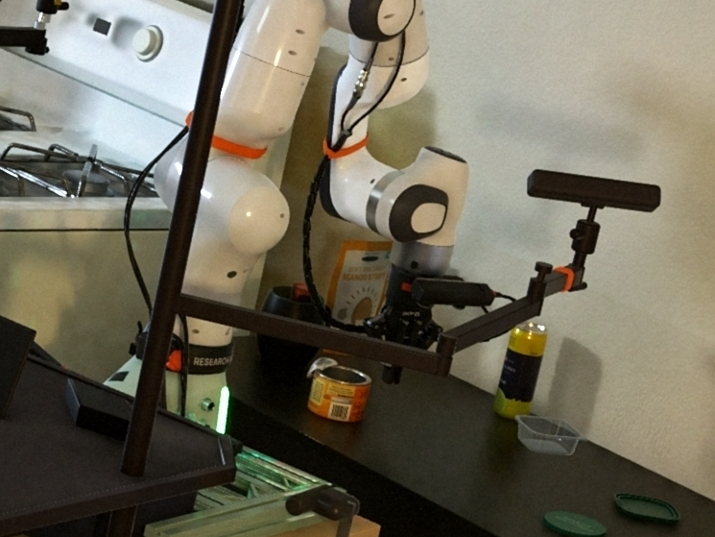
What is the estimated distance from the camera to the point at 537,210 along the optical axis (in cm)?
454.2

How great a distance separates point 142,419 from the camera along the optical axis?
3.434 meters

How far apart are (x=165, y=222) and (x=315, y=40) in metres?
0.839

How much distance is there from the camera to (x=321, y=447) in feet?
13.716

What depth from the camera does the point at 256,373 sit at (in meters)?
4.451

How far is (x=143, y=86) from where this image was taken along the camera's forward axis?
4829mm

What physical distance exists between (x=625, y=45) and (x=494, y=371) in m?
0.572

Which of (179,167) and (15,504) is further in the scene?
(179,167)

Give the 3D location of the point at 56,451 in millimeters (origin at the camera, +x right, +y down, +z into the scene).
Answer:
(-361, 220, 3478)

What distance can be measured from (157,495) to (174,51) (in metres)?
1.504

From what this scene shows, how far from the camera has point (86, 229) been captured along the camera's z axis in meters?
4.499

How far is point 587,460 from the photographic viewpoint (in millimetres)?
4379

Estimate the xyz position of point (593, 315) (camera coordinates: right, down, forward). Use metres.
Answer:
(0.363, 0.072, 4.470)

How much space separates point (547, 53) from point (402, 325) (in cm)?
54.0

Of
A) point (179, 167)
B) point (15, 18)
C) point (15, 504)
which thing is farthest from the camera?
point (15, 18)

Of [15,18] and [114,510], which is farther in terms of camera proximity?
[15,18]

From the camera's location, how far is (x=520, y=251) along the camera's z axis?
14.991 ft
